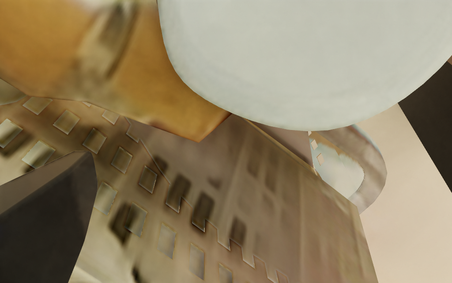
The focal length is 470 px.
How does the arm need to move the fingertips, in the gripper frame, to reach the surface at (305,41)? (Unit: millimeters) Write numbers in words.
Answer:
Nine millimetres to the right, then twenty-three millimetres up, then thirty millimetres forward
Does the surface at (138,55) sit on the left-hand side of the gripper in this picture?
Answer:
Yes
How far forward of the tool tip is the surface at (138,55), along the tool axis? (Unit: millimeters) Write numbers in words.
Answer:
Sixty-seven millimetres
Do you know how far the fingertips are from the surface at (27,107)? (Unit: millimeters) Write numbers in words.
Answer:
One hundred eighty-nine millimetres
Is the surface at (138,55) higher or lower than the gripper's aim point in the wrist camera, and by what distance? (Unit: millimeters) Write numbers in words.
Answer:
Eight millimetres up
